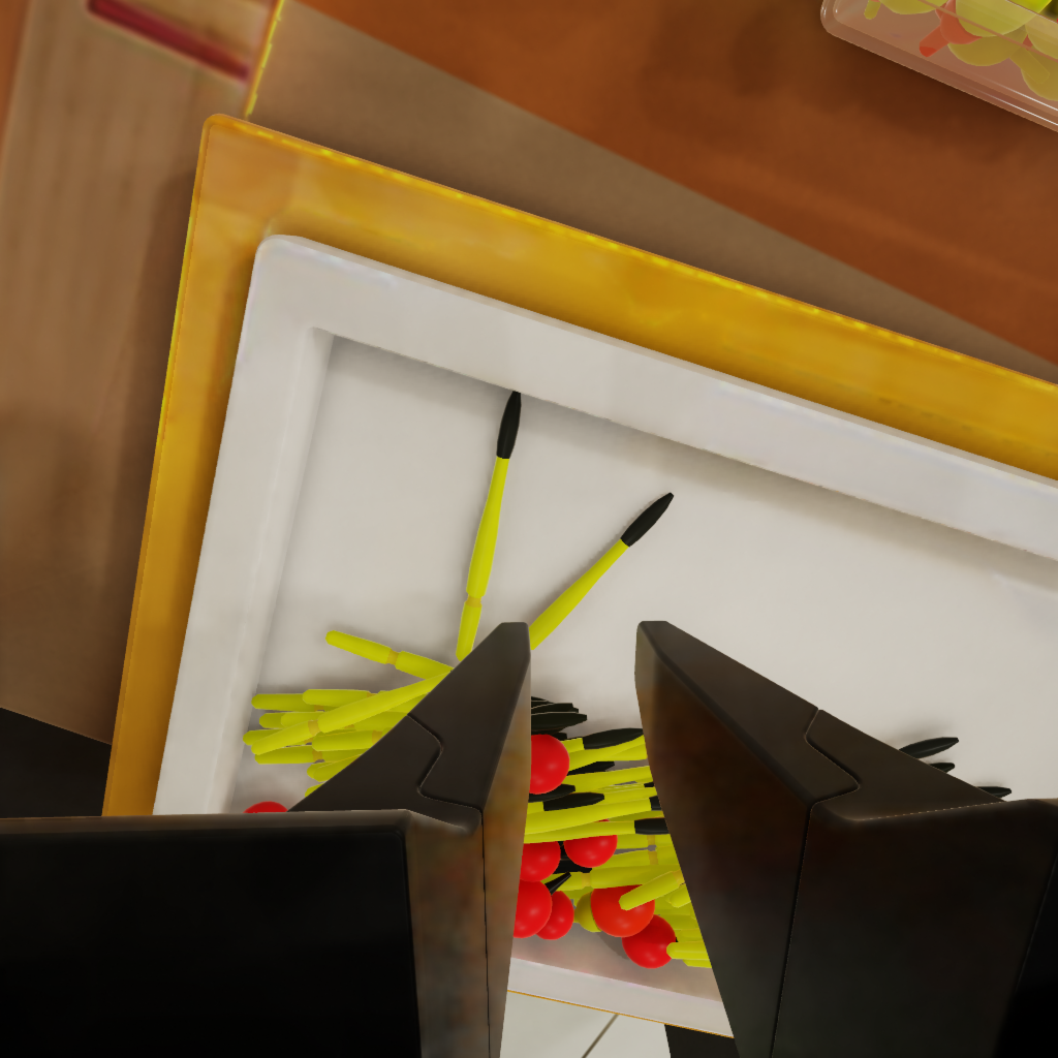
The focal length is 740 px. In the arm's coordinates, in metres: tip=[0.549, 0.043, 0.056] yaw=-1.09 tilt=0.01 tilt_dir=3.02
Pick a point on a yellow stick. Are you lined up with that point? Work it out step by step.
Yellow stick: at (485, 535)
Going straight down, the gripper lands at: (561, 541)
Error right in the image ≈ -0.015 m
Error up in the image ≈ 0.003 m
Image right, in the arm's axes = (cos(yaw), sin(yaw)) = (cos(-1.09), sin(-1.09)) = (0.462, -0.887)
Image up, in the arm's axes = (-sin(yaw), cos(yaw)) = (0.887, 0.462)
Move = error right × image right + error up × image up = -0.015 × (0.462, -0.887) + 0.003 × (0.887, 0.462) = (-0.004, 0.015) m
Goal = tip + move = (0.549, 0.043) + (-0.004, 0.015) = (0.545, 0.058) m
Length of the move = √((-0.004)² + 0.015²) = 0.016 m
Lined up (within 0.02 m)? 0.016 < 0.02, so yes
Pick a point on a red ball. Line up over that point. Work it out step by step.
Red ball: at (581, 854)
Going straight down, the gripper lands at: (561, 541)
Error right in the image ≈ 0.004 m
Error up in the image ≈ -0.072 m
Image right, in the arm's axes = (cos(yaw), sin(yaw)) = (cos(-1.09), sin(-1.09)) = (0.462, -0.887)
Image up, in the arm's axes = (-sin(yaw), cos(yaw)) = (0.887, 0.462)
Move = error right × image right + error up × image up = 0.004 × (0.462, -0.887) + (-0.072) × (0.887, 0.462) = (-0.062, -0.037) m
Goal = tip + move = (0.549, 0.043) + (-0.062, -0.037) = (0.487, 0.006) m
Length of the move = √((-0.062)² + (-0.037)²) = 0.072 m
Lined up before moving (within 0.02 m)? 0.072 ≥ 0.02, so no
